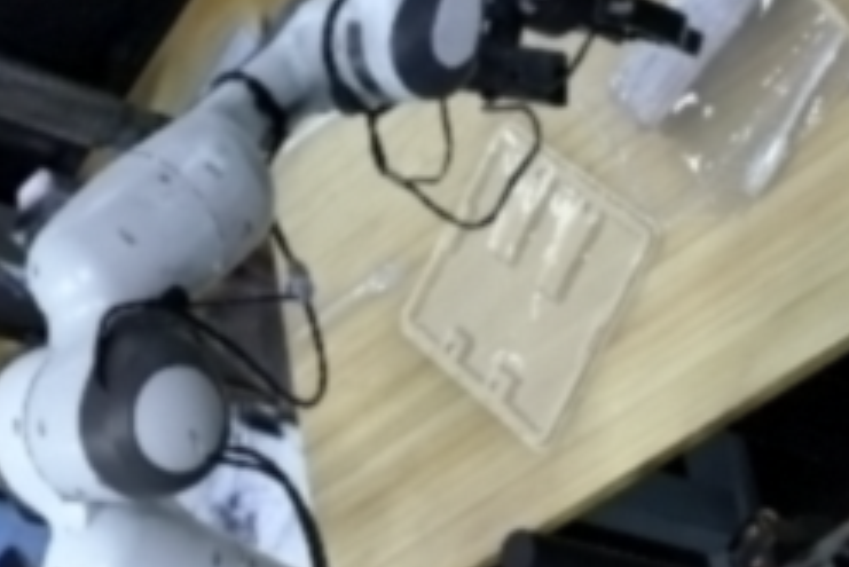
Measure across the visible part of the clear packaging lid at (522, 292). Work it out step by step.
True size ≈ 23.3 cm
Endpoints: (470, 391), (587, 171)
Size in pixels = √((587 − 470)² + (391 − 171)²) = 249 px
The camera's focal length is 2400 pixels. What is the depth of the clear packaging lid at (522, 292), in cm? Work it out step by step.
Depth = focal length × true size ÷ size in pixels = 2400 × 23.3 ÷ 249 = 224.6 cm
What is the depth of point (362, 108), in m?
1.846
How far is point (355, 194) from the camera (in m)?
2.462
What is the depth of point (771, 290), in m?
2.016
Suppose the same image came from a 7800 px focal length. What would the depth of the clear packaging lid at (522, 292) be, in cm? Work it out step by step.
Depth = focal length × true size ÷ size in pixels = 7800 × 23.3 ÷ 249 = 729.9 cm
